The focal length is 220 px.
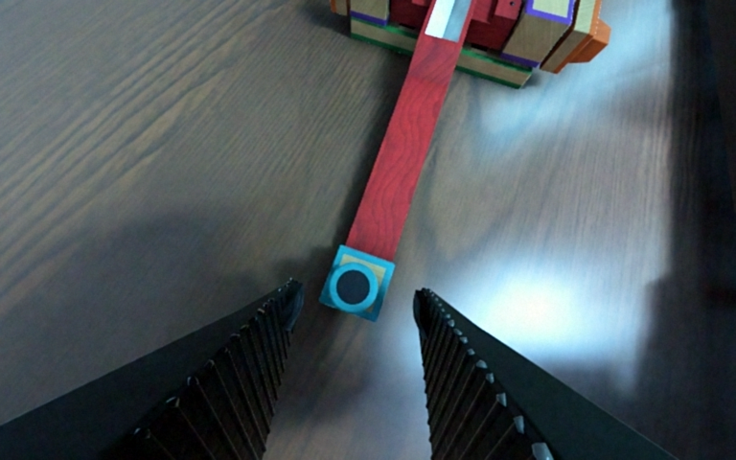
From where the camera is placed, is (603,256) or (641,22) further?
(641,22)

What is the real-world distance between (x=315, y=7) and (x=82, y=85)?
0.204 meters

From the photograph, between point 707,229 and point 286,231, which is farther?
point 707,229

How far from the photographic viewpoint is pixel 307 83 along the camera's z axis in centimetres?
18.7

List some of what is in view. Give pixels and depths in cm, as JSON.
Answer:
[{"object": "purple-bordered block", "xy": [534, 34], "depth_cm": 16.0}, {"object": "cap", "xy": [587, 26], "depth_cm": 15.0}, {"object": "plank", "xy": [390, 210], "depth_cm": 13.8}, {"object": "turquoise toy", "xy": [358, 285], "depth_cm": 8.4}]

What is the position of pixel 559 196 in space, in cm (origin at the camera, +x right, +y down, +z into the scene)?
(14.8, -2.6, 17.1)

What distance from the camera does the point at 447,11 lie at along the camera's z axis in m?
0.159

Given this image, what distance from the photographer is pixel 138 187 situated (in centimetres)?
15.3

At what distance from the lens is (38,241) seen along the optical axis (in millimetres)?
140

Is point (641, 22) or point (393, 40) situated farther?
point (641, 22)

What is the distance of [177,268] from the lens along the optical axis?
0.140 m

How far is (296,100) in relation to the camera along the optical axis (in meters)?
0.182

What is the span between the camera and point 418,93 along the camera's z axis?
15.3cm

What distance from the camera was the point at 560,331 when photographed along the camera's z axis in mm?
144

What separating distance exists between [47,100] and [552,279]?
1.289 ft

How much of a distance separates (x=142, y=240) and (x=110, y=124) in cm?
9.9

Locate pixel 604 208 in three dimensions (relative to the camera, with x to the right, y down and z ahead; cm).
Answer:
(18.2, -1.7, 17.1)

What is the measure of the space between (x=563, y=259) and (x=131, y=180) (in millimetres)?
308
